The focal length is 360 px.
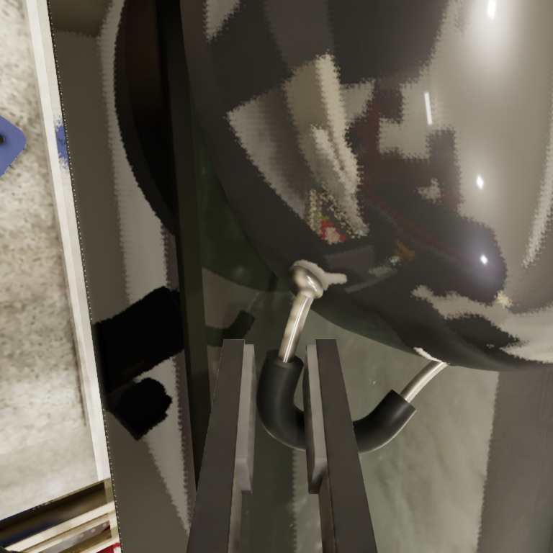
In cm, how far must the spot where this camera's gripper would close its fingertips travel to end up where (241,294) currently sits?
6.4

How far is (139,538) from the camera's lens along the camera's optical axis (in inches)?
6.20

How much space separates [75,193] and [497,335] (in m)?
0.134

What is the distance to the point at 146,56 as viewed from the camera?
0.415 feet

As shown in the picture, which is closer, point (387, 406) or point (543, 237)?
point (543, 237)

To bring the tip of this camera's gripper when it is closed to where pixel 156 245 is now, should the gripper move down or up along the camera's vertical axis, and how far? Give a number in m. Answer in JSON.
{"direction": "up", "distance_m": 0.043}

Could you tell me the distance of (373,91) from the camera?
0.204ft

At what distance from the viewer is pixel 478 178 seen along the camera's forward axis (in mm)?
63

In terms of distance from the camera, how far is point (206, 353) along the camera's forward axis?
0.581 ft

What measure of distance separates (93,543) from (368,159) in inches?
22.48

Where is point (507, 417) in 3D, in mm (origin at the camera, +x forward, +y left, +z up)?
(389, -249, -152)

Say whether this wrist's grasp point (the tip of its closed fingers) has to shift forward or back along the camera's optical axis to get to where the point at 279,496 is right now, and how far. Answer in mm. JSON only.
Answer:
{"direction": "forward", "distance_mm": 96}

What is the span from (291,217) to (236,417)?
55 millimetres

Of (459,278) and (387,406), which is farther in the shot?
(387,406)

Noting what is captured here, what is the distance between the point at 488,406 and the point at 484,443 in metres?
0.042

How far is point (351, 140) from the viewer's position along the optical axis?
68 mm

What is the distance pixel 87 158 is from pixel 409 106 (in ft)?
0.350

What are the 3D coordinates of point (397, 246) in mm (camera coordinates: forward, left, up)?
(77, -26, 6)

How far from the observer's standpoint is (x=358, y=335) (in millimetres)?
236

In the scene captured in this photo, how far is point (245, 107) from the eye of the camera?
0.275 ft

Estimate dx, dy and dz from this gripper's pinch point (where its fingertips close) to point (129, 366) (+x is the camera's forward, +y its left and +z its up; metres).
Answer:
(0.017, 0.059, -0.005)

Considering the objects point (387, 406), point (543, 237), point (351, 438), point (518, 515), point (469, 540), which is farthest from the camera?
point (518, 515)

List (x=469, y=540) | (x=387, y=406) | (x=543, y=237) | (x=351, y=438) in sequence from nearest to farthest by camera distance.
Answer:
(x=543, y=237), (x=351, y=438), (x=387, y=406), (x=469, y=540)

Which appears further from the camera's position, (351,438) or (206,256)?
(206,256)

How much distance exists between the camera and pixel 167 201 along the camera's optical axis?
13.9 centimetres

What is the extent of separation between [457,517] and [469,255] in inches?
16.07

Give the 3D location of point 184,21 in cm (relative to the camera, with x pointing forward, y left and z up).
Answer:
(9.6, 2.4, 6.8)
